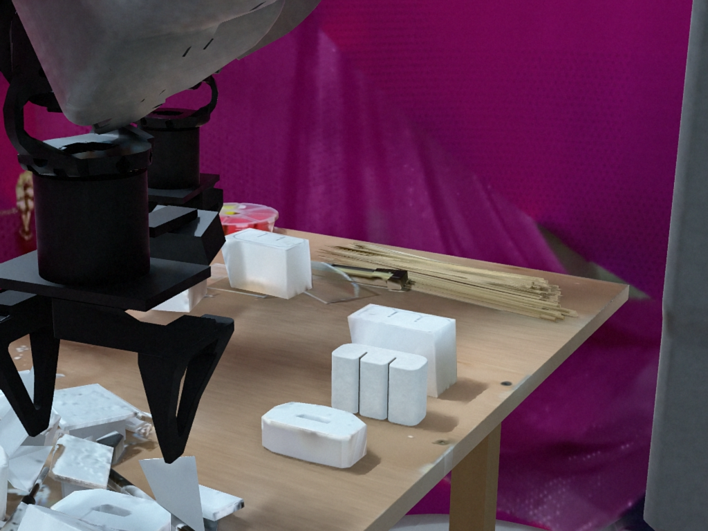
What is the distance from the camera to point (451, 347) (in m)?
0.825

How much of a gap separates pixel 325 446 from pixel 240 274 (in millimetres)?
387

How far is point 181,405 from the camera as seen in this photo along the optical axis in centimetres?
56.8

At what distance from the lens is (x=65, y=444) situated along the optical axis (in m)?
0.660

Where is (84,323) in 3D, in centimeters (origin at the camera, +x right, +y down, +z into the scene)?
(-13.5, 2.9, 52.7)

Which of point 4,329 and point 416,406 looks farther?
point 416,406

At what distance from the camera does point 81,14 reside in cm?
36.4

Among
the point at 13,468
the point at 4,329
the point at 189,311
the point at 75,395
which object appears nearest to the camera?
the point at 4,329

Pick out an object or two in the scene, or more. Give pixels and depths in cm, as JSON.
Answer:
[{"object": "styrofoam offcut", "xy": [66, 402], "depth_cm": 71.2}, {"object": "white styrofoam block", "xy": [353, 369], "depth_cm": 77.0}]

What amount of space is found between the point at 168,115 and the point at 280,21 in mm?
140

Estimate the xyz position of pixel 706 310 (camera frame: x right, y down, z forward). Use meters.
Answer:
(0.171, 0.022, 0.511)

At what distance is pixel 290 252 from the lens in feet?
3.338

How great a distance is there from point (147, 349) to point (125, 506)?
5.12 inches

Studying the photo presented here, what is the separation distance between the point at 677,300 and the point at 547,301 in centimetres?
49.7

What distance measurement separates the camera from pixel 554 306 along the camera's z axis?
39.53 inches

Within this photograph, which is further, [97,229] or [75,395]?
[75,395]

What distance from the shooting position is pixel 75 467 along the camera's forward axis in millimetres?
642

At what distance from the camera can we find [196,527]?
61.2 cm
